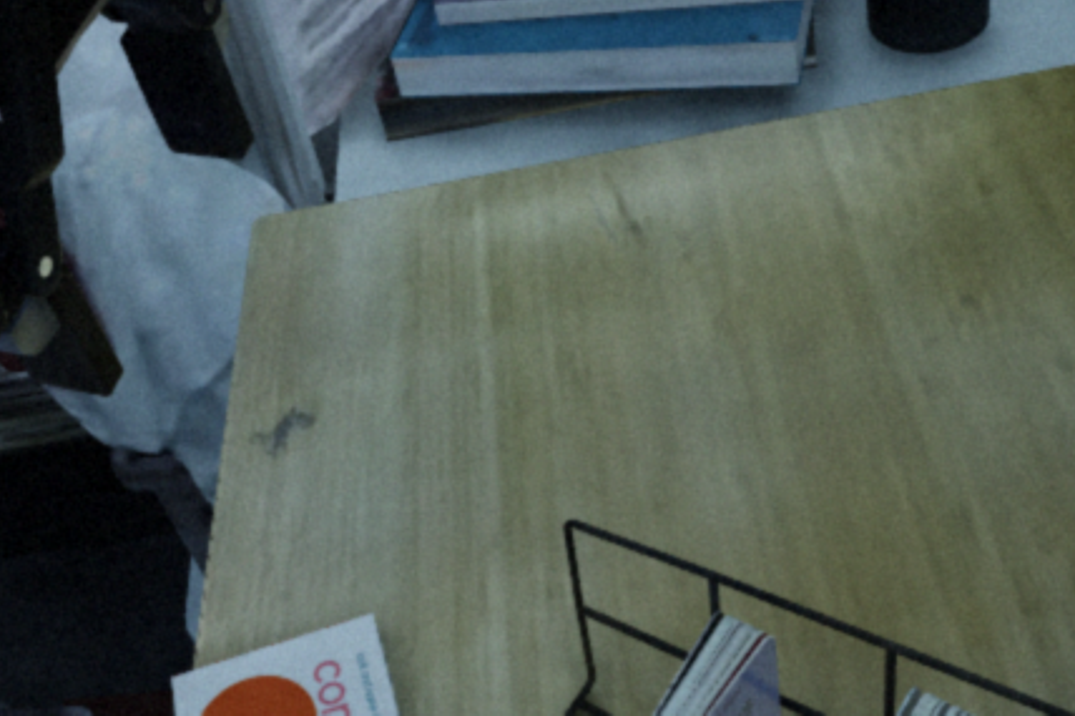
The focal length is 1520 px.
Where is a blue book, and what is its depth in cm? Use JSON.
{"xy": [694, 56], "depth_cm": 99.2}
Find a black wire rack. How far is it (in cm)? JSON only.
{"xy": [581, 702], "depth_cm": 65.9}
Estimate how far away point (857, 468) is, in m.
0.720
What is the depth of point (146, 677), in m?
1.703
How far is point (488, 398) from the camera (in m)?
0.820
